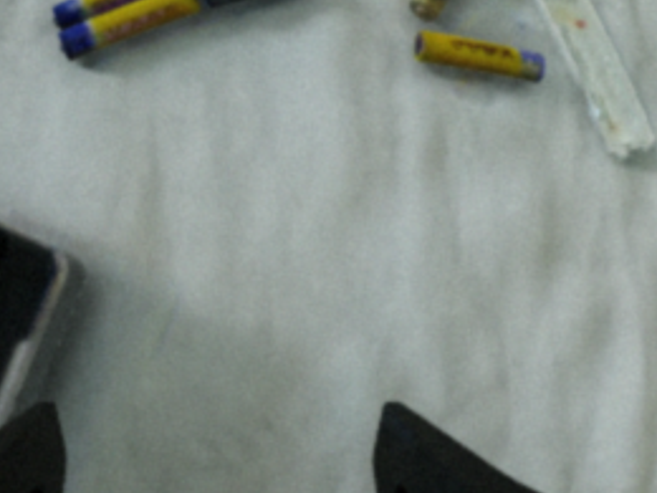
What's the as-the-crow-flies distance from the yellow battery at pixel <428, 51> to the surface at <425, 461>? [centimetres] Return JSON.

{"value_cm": 13.3}

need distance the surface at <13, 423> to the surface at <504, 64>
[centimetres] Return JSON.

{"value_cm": 16.8}

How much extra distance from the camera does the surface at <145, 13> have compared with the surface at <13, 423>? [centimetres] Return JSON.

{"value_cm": 8.4}

